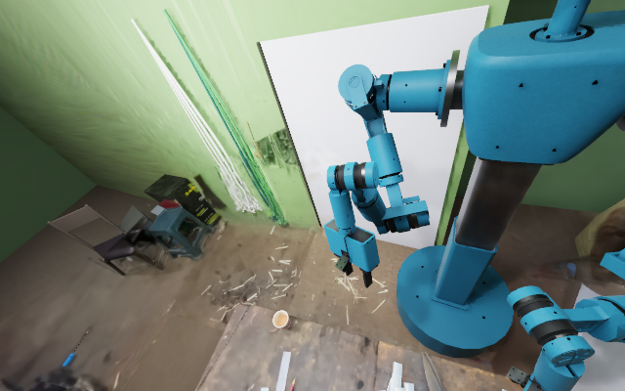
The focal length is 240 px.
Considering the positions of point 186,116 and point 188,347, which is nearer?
point 186,116

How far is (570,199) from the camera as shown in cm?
169.6

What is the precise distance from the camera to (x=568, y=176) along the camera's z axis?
1584 mm

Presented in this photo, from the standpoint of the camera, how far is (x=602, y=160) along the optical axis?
1.444 metres

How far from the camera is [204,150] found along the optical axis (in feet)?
6.736

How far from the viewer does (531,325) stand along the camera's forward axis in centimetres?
38.7

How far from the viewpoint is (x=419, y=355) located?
64.6 cm

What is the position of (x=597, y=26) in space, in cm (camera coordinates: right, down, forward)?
(51.6, -30.5, 43.8)

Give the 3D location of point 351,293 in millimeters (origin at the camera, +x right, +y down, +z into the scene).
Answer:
(274, 698, 1717)

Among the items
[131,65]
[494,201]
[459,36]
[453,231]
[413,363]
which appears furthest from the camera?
[131,65]

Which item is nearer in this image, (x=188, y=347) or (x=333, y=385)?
(x=333, y=385)

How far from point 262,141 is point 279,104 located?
0.353 metres

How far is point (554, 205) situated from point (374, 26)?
1.917 m

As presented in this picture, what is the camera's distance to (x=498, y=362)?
4.244 feet

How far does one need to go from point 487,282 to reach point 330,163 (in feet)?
3.586

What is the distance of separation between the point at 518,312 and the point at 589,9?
1.443m

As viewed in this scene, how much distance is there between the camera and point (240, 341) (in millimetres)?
777

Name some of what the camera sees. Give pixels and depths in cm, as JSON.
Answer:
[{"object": "long white strip", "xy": [286, 360], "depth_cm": 70.9}]
